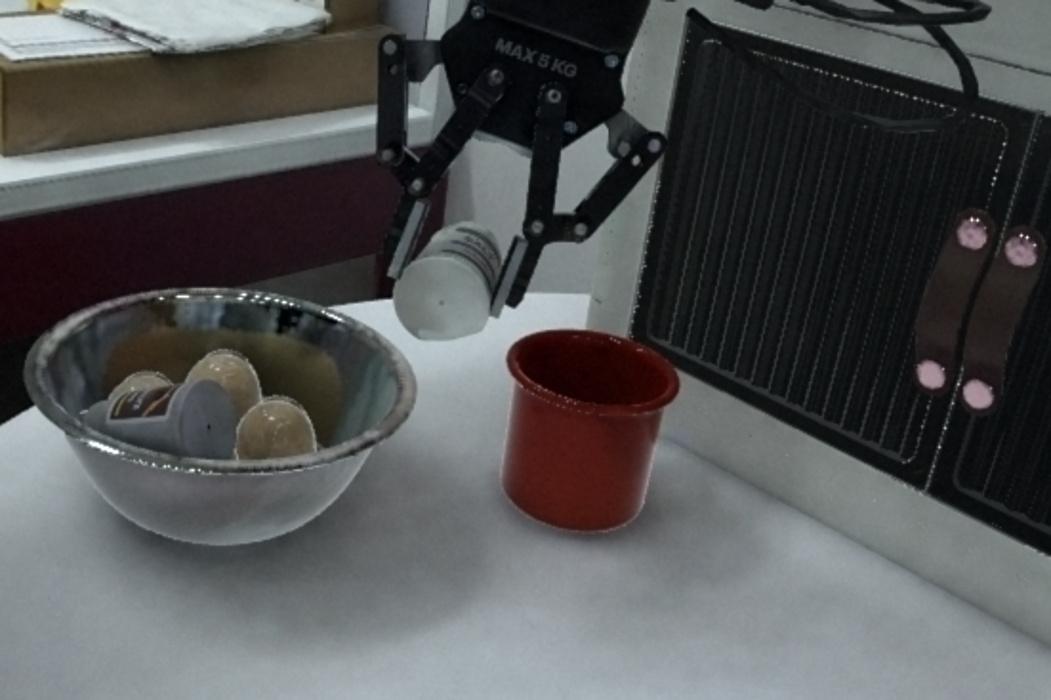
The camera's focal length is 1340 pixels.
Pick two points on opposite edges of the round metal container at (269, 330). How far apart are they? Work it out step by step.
Physical size ≈ 17.3 cm
Edges: (45, 416), (407, 416)
Size in the image = 407 - 45 = 362 px
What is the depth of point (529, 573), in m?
0.67
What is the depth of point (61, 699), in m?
0.56
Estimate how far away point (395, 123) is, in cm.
58.9
